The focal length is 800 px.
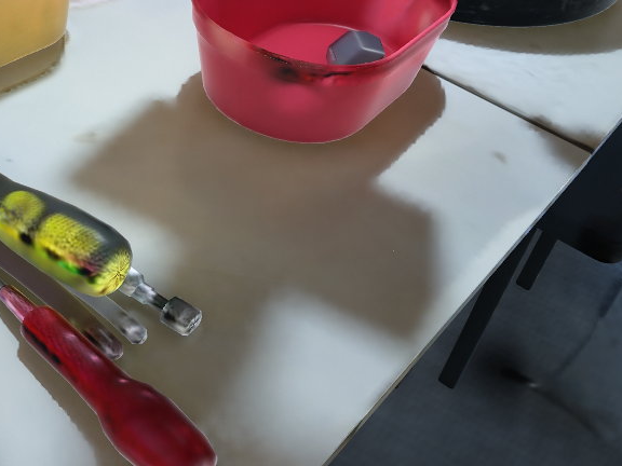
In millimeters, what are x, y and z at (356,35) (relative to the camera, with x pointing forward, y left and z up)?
(568, -32, 141)

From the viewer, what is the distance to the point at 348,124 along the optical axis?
48.4cm

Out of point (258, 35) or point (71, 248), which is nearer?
point (71, 248)

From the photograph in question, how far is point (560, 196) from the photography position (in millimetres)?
1076

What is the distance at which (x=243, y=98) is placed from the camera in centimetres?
46.8

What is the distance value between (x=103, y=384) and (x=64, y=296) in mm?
58

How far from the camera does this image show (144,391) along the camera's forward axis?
12.04 inches

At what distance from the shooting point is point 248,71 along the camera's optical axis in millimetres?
450

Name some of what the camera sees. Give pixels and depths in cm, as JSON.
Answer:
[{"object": "yellow black screwdriver", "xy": [57, 224], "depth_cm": 34.0}, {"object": "red screwdriver", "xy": [133, 407], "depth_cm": 29.9}]

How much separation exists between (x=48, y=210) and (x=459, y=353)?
1020 mm

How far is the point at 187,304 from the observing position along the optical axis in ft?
1.181

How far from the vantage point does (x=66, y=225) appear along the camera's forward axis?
33.9cm

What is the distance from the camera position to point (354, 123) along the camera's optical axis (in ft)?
1.604

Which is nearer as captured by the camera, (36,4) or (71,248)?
(71,248)

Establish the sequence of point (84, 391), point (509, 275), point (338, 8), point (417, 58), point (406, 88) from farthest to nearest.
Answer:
point (509, 275) > point (338, 8) > point (406, 88) > point (417, 58) > point (84, 391)

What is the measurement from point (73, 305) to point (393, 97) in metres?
0.271

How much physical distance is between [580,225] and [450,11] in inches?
23.57

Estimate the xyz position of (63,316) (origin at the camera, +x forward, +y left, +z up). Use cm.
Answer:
(34.7, 11.0, -3.7)
